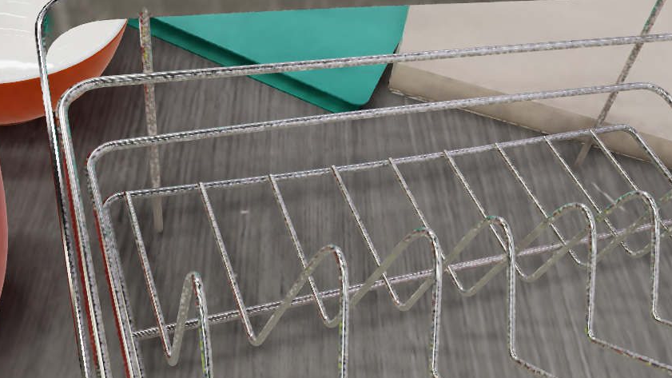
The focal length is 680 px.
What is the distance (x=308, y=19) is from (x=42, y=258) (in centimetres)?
20.7

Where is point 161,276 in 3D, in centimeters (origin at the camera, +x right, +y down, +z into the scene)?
(-7.3, 3.7, 28.6)

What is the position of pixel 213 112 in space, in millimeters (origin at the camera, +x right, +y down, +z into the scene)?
(-63, -40, 353)

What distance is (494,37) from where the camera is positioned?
0.426 meters

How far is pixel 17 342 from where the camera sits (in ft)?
0.837

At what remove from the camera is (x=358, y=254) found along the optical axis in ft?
1.037

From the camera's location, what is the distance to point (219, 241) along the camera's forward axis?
0.266 metres

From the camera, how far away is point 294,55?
0.379 m

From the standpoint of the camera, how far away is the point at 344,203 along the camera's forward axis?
334mm

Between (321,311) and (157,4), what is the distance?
124 millimetres

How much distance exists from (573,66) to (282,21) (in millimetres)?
182

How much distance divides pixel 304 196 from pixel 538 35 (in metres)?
0.209

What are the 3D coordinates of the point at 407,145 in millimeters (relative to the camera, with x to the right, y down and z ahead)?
(39, -23, 369)

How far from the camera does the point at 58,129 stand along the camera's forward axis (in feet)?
0.721

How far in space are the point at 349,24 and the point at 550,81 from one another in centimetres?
12.5

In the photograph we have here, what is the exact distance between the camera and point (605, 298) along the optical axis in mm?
333

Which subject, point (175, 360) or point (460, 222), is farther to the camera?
point (460, 222)

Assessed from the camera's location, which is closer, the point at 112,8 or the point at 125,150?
the point at 112,8

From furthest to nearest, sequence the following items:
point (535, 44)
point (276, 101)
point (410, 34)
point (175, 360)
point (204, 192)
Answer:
point (410, 34), point (276, 101), point (535, 44), point (204, 192), point (175, 360)

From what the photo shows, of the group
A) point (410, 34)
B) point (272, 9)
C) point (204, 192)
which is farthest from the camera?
point (410, 34)

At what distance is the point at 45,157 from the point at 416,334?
18.5cm

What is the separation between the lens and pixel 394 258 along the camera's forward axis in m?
0.220
